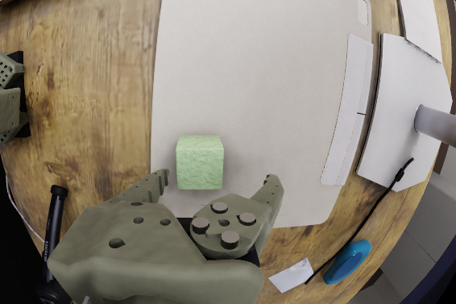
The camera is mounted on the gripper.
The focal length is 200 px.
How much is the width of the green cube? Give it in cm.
3.3 cm
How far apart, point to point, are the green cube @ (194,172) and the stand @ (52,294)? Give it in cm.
21.1 cm
